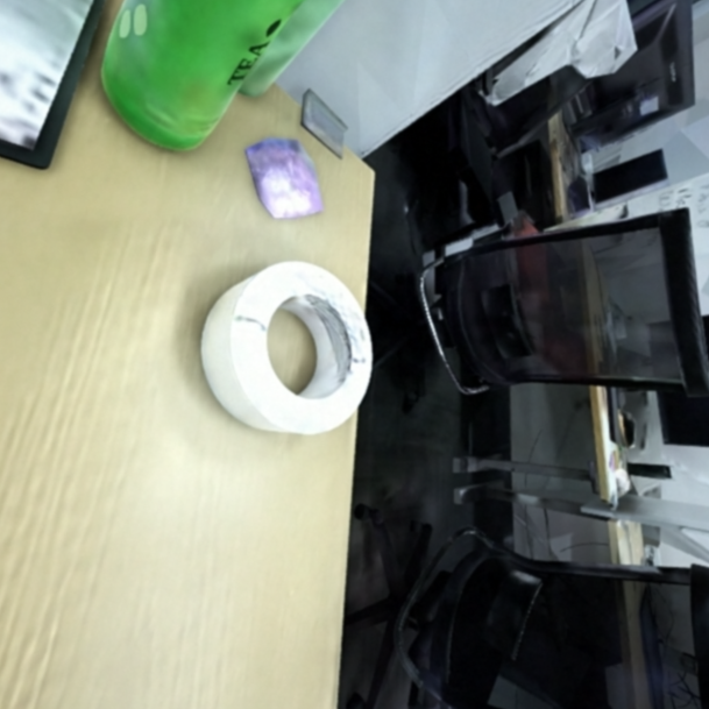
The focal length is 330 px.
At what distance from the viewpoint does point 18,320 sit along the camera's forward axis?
0.573 ft

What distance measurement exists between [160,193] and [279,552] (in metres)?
0.28

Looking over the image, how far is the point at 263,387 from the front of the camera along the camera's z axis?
0.717 ft

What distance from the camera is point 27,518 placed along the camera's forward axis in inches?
6.67

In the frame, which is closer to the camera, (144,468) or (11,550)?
(11,550)

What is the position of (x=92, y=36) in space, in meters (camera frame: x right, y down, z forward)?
(-0.165, -0.201, 0.209)

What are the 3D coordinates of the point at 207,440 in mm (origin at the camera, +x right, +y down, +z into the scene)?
(-104, 61, 236)

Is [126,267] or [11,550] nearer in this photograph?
[11,550]

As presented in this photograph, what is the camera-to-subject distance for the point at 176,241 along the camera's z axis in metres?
0.23

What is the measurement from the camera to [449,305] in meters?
1.15

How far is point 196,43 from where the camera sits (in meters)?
0.17

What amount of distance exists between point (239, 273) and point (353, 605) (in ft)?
4.72

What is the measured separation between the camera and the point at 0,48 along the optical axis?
17.5cm

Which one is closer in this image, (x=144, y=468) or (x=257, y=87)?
(x=144, y=468)

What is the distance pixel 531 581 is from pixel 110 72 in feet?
4.44

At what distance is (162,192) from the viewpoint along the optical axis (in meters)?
0.23

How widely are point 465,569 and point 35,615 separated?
116.3cm

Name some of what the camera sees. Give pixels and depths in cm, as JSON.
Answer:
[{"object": "white tape roll", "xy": [257, 384], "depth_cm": 21.6}, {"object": "small purple packet", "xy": [274, 167], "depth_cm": 29.5}]
